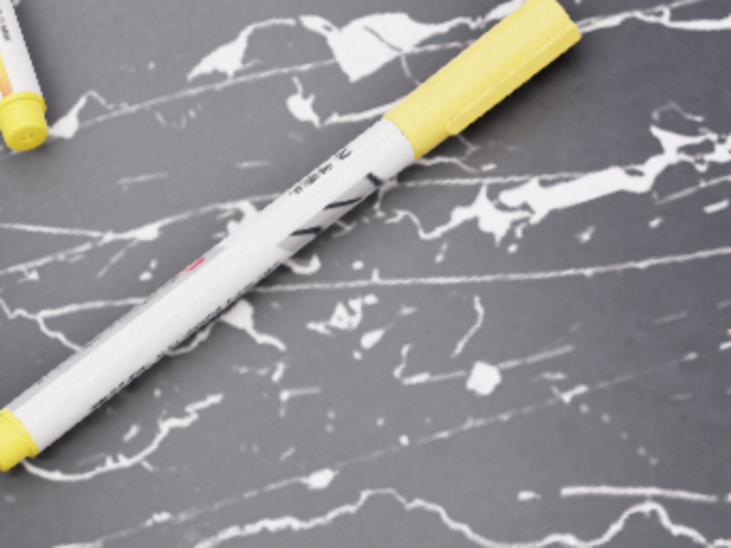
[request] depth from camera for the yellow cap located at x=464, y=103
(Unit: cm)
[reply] It's roughly 91.4 cm from the lens.
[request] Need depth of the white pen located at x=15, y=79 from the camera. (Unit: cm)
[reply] Roughly 92.7 cm from the viewpoint.
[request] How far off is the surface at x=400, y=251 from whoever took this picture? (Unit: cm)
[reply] 91.0 cm or so.
